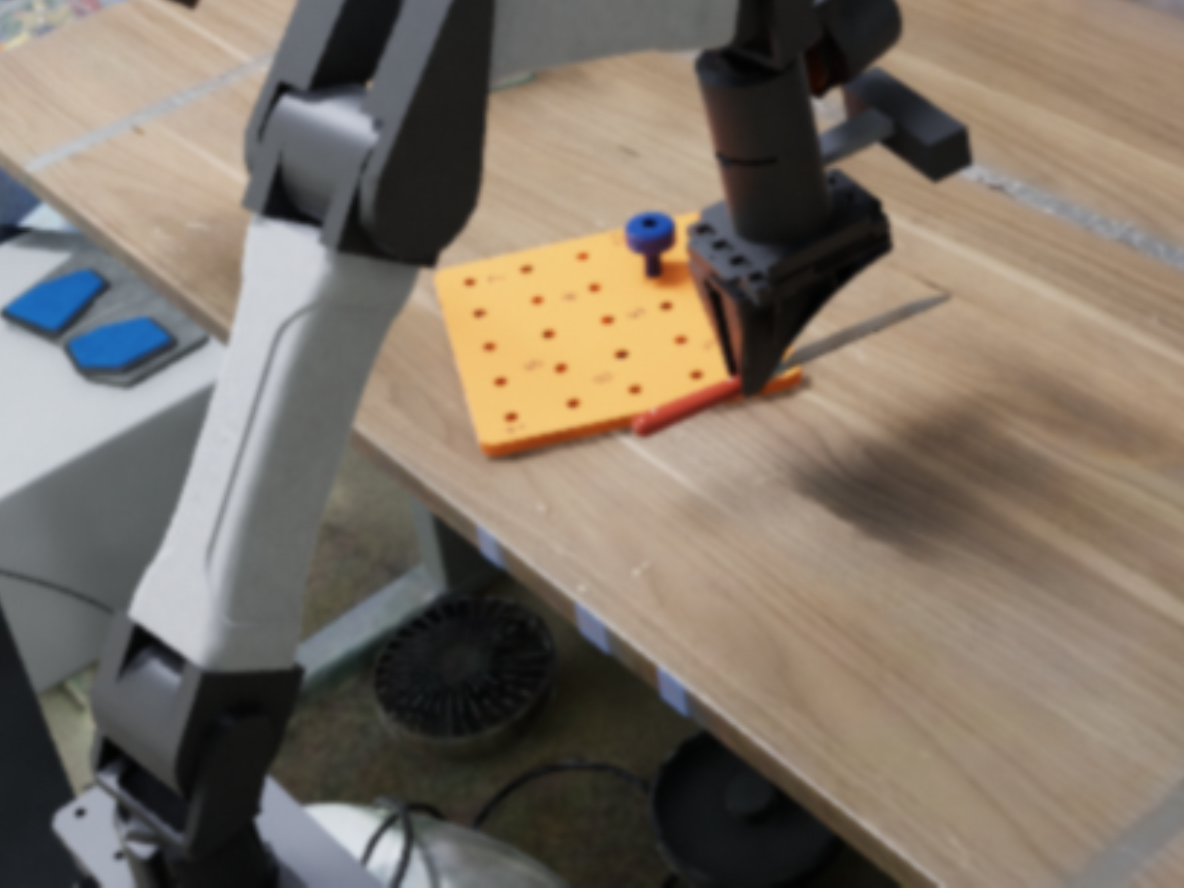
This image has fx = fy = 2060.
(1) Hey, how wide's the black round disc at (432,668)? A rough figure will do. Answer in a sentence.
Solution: The breadth of the black round disc at (432,668) is about 20 centimeters.
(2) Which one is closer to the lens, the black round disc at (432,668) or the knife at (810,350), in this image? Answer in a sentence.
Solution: Between the knife at (810,350) and the black round disc at (432,668), the nearer to the camera turns out to be the knife.
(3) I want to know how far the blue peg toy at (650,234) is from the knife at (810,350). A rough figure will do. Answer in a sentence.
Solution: In the real scene, the blue peg toy at (650,234) and the knife at (810,350) are separated by 18 centimeters, point to point.
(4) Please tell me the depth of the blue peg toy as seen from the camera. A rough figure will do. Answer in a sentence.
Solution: The estimated depth of the blue peg toy from the camera is 135 centimeters.
